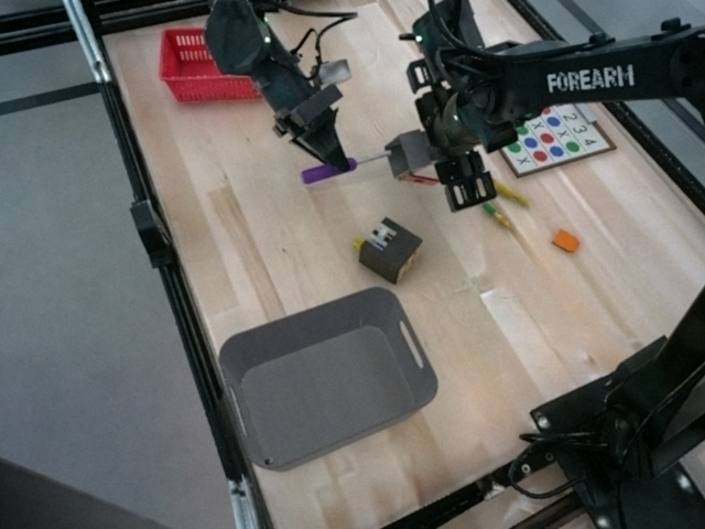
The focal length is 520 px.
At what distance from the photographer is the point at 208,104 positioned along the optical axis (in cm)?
80.7

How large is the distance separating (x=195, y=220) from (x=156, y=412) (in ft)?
2.85

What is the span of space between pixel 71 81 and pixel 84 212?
0.61 m

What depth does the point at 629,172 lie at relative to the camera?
782 millimetres

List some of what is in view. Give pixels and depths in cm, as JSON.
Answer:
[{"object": "grey container", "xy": [316, 409], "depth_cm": 58.0}, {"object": "block", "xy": [380, 261], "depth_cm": 63.8}]

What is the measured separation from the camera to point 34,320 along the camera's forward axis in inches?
58.98

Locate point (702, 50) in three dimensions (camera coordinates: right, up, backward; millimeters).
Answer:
(192, 118, -279)

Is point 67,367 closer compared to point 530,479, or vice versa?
point 530,479

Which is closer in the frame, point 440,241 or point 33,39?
point 440,241

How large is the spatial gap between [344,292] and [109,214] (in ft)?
4.23

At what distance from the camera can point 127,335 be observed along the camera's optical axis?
148.8cm

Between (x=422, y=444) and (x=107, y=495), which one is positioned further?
(x=107, y=495)

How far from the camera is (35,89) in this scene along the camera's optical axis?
76.34 inches

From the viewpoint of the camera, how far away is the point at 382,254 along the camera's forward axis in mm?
636

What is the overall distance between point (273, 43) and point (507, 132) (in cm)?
29.1

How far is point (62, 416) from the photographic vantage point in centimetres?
137.1

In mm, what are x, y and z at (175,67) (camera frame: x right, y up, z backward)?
(-271, 303, -821)

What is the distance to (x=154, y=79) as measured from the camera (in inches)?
32.54
